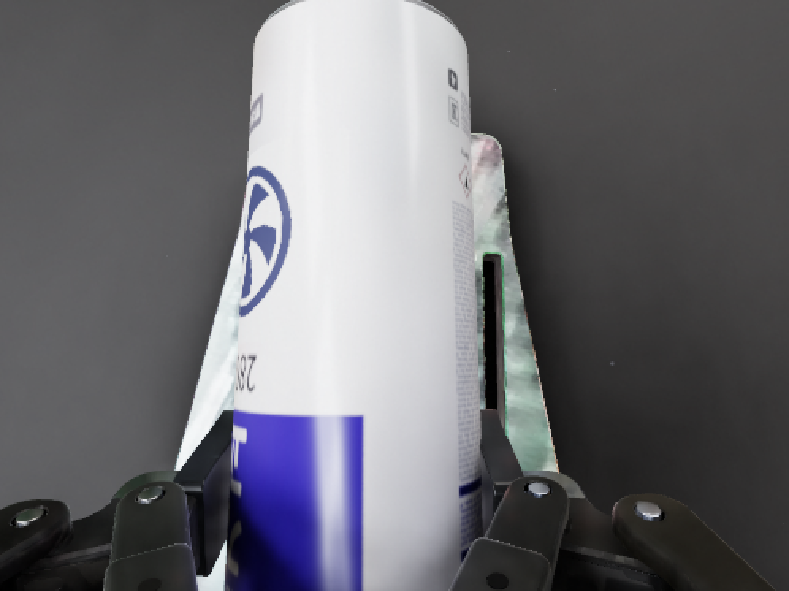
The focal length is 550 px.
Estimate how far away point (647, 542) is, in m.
0.09
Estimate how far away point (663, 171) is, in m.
0.30
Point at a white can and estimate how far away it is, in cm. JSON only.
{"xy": [323, 159], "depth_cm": 12.2}
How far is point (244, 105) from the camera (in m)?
0.31
